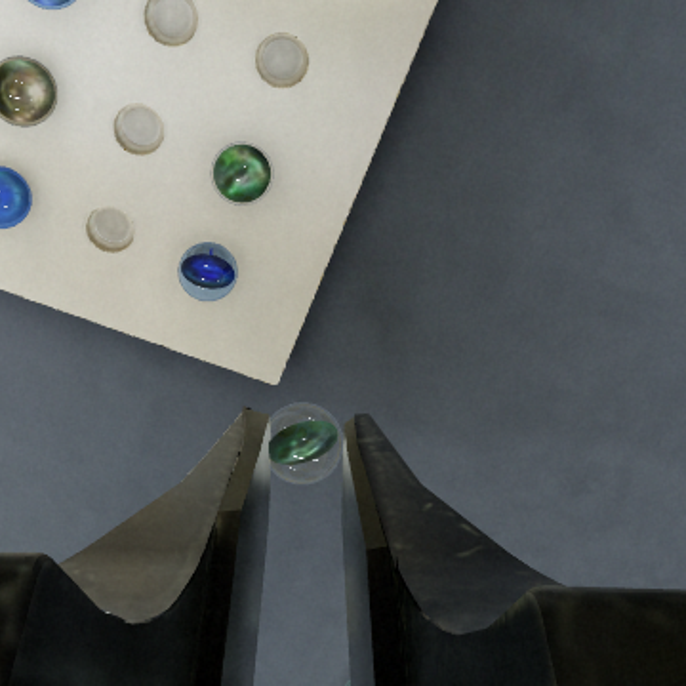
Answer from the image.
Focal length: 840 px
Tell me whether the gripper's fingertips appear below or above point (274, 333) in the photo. Below
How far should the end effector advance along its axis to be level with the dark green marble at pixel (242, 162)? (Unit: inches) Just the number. 2.2
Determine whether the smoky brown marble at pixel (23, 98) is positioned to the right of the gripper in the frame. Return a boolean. False
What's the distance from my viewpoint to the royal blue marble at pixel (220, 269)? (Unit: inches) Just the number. 7.3
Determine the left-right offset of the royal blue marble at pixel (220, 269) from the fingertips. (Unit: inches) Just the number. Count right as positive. -0.8
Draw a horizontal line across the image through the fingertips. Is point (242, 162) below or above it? Above
